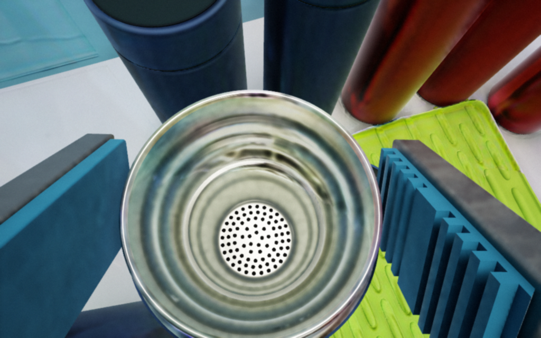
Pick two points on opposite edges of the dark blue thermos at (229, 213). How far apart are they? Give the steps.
True size ≈ 5.2 cm
Edge pixels: (119, 213), (382, 213)
Apparent size = 382 − 119 = 263 px
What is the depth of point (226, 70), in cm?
18.0
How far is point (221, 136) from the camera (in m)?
0.09
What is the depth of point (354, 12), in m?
0.18
